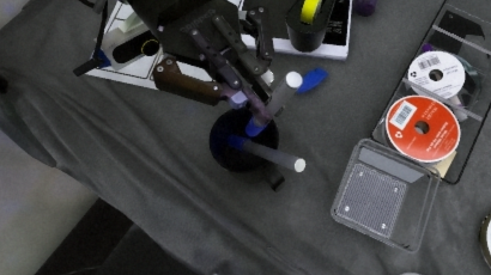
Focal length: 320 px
How far does the marker at (290, 80) lie from the point of view of this shot in inches? Format: JSON
Answer: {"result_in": 9.0}
gripper aperture needed for the empty clear container at (385, 184) in inches? Format: JSON
Answer: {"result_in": 4.0}
I'd like the distance from the camera to the black tape dispenser at (303, 43). Answer in inches. Format: JSON
Answer: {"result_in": 19.3}
Which one is farther, camera-wise: the clear container at (466, 0) or the empty clear container at (385, 184)? Format: JSON
Answer: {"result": "clear container"}
